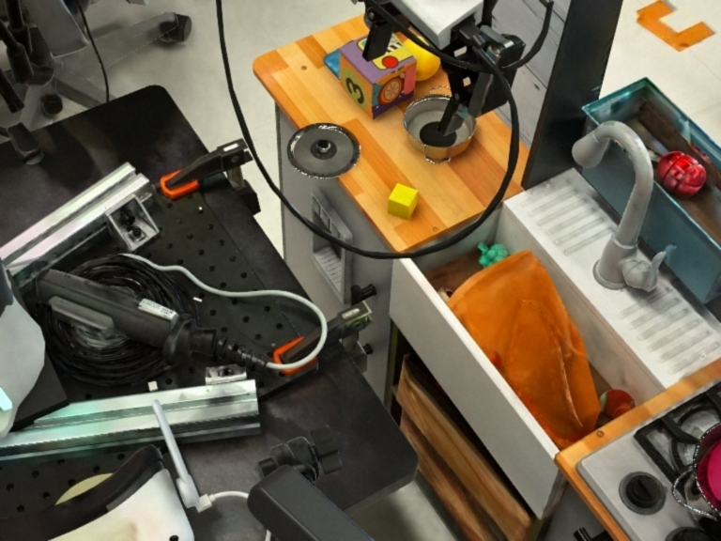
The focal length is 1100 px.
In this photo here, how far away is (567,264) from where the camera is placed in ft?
4.557

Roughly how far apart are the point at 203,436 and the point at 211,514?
74 mm

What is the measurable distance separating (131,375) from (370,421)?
24.5 cm

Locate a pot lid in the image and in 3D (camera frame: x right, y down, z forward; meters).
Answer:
[314, 158], at (-0.061, -0.150, 1.476)

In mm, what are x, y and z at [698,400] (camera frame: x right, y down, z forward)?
(384, 147, 1251)

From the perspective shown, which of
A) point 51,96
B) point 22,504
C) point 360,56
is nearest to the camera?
point 22,504

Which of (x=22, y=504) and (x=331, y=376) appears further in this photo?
(x=331, y=376)

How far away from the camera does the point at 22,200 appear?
1.254 m

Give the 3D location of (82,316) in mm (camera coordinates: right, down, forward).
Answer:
(-277, 45, 1099)

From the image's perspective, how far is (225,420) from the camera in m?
1.044

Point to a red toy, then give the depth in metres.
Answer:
[675,172], 1.277 metres

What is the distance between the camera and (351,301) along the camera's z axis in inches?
61.03

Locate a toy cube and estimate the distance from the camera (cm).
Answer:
(378, 76), 145.9 cm

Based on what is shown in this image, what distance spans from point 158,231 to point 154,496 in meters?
0.346

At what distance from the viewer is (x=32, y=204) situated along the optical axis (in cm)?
125.1

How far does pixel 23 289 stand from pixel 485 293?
21.92 inches

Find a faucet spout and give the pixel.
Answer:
[581, 149]

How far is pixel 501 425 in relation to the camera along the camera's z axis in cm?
134.0

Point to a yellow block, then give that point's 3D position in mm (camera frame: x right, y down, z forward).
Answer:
[407, 197], at (60, -93, 1405)

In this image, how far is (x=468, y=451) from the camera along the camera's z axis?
1539 millimetres

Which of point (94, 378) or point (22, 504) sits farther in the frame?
point (94, 378)

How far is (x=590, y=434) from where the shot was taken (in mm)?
1252
